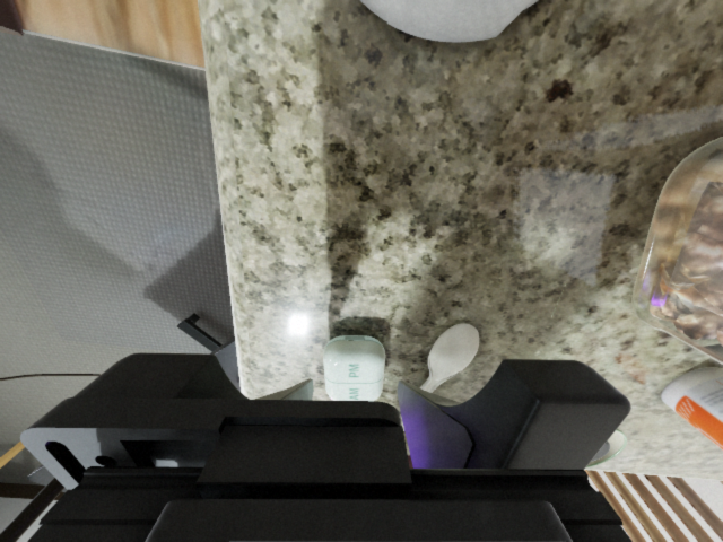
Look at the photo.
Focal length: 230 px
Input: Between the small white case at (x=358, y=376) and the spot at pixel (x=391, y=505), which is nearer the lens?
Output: the spot at pixel (x=391, y=505)
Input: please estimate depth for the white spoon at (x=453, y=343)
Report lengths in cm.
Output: approx. 16.3 centimeters
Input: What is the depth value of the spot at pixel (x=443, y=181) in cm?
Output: approx. 12.3 centimeters
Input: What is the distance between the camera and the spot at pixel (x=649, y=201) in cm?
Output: approx. 12.9 centimeters
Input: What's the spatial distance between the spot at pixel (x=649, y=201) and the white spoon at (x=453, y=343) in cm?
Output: approx. 13.8 centimeters
